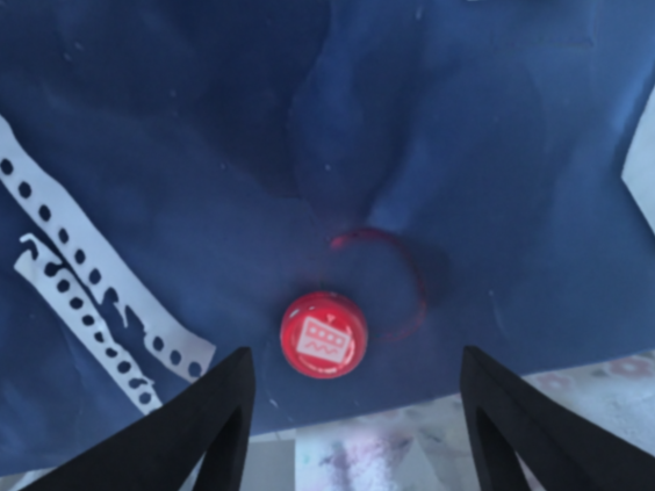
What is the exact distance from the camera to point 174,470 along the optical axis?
0.069 metres

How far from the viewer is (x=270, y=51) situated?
0.144 metres

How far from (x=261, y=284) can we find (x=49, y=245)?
0.087 m

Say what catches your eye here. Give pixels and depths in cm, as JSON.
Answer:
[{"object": "red short cylinder", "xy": [314, 341], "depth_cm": 17.5}, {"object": "short perforated strip", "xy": [50, 284], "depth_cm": 17.8}]

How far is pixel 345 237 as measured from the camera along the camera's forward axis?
17.2 centimetres

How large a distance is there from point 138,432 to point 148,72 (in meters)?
0.122

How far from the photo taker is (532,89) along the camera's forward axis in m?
0.149

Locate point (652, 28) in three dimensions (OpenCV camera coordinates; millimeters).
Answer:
(107, -72, 141)

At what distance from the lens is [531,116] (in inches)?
6.01

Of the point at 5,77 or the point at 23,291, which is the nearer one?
the point at 5,77

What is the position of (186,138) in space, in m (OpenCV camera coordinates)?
(-0.051, -0.039, 0.157)

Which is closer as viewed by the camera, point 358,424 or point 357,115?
point 357,115

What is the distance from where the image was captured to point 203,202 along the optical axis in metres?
0.167

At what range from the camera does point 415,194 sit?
0.165 meters

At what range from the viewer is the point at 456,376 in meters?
0.205

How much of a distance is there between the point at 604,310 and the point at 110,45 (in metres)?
0.217

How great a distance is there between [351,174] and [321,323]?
59mm

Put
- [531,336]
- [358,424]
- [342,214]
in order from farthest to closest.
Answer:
[358,424] → [531,336] → [342,214]
